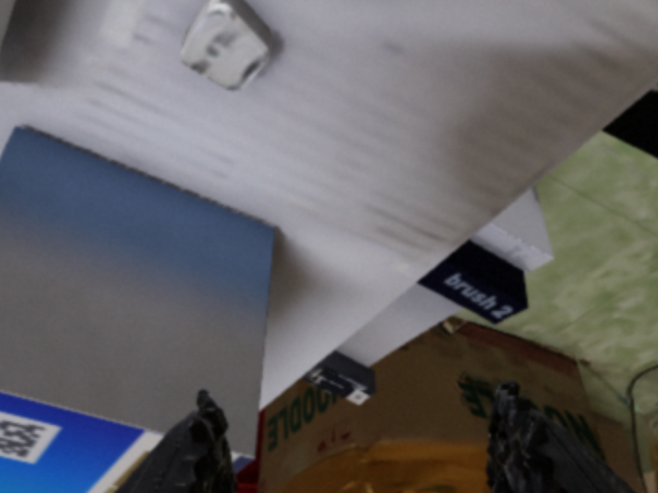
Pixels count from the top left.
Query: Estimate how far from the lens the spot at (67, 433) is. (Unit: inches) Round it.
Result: 6
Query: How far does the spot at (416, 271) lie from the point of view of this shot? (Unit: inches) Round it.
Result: 9
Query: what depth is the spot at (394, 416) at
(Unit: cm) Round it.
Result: 104
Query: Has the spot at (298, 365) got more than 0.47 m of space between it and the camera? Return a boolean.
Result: false
